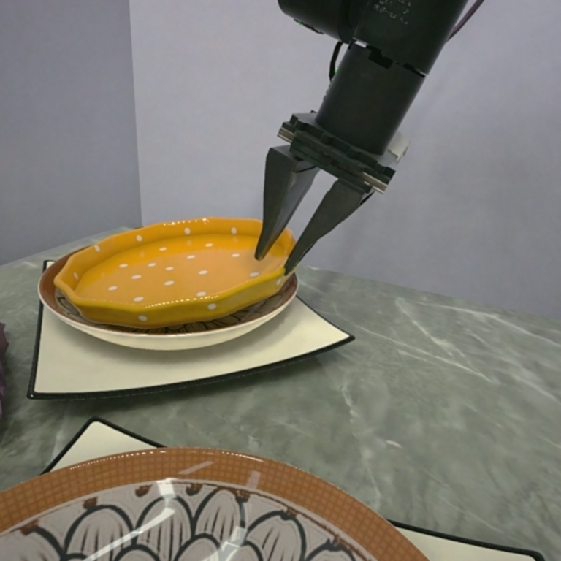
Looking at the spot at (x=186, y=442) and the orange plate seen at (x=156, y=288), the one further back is the orange plate seen at (x=156, y=288).
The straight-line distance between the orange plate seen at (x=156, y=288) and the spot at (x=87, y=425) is 0.14 m.
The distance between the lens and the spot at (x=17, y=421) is 0.26 m.
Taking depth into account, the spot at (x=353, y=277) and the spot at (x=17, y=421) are 0.36 m apart.
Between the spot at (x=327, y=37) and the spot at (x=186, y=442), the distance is 0.44 m.
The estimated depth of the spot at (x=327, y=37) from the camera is 0.49 m.
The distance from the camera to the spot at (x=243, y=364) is 0.30 m.
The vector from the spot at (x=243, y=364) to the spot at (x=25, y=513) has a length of 0.16 m.
